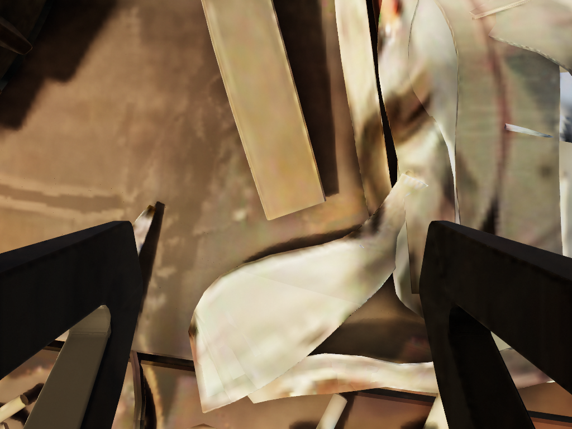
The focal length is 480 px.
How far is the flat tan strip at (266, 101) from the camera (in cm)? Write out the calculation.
True size ≈ 2.0 cm
Edges: (231, 111), (297, 93)
Size in the image = √((297 − 231)² + (111 − 93)²) = 68 px
Distance = focal length × true size / size in the image = 480 × 2.0 / 68 = 14.1 cm
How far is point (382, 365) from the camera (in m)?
0.135
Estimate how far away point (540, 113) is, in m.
0.121
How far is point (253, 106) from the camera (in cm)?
14.1
